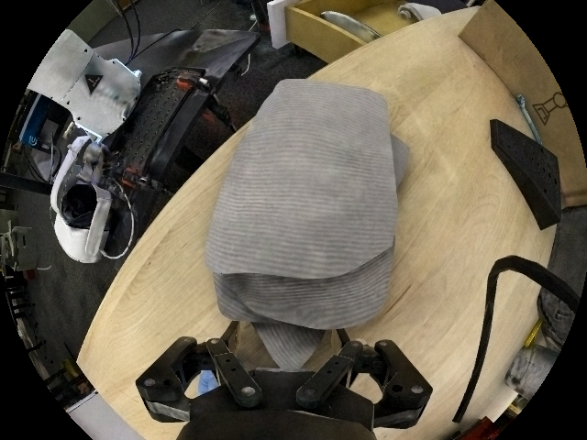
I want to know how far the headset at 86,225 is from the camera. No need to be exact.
In this image, the depth of the headset at 86,225 is roughly 23 cm.
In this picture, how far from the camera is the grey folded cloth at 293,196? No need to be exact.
The grey folded cloth at 293,196 is at a depth of 14 cm.
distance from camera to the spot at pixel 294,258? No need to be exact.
The spot at pixel 294,258 is at a depth of 12 cm.
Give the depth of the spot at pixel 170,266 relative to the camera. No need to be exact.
Along the camera's viewing axis, the spot at pixel 170,266 is 18 cm out.
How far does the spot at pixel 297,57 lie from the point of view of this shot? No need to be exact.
The spot at pixel 297,57 is at a depth of 113 cm.
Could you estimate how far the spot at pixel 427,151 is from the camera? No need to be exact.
From the lens, the spot at pixel 427,151 is about 18 cm away.
